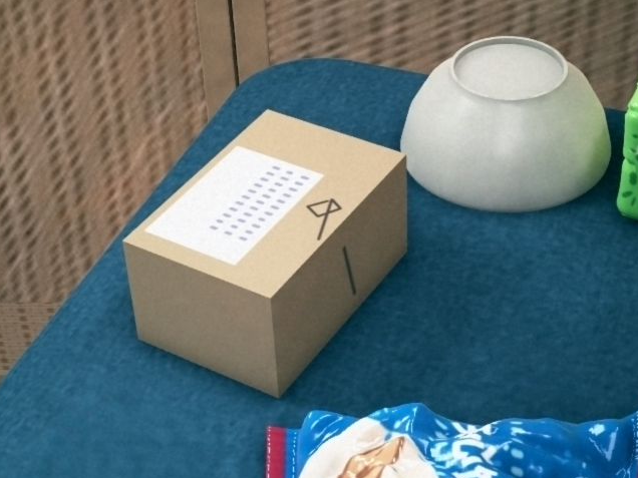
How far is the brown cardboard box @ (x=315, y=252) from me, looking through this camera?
26.4 inches
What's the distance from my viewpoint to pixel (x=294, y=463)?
25.4 inches
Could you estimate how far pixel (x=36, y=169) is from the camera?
57.8 inches
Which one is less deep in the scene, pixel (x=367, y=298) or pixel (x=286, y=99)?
Pixel (x=367, y=298)
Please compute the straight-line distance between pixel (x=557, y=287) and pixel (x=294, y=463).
6.9 inches
